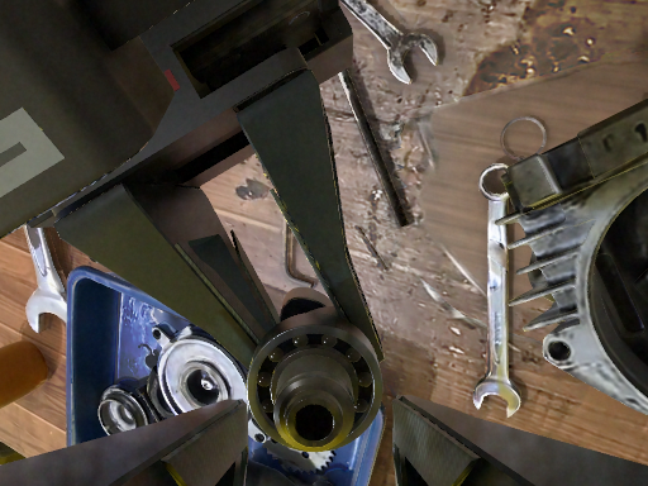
### The double open-ended wrench at (386,29) is how far from the camera? (Unit: millimeters)
304 millimetres.

### Tell me the distance between the camera and the combination wrench at (499,237). (Unit: millimeters)
308 millimetres.

### How much is the distance from the double open-ended wrench at (386,29) to the long bolt at (389,186)? (Unit: millimeters)
91 millimetres.

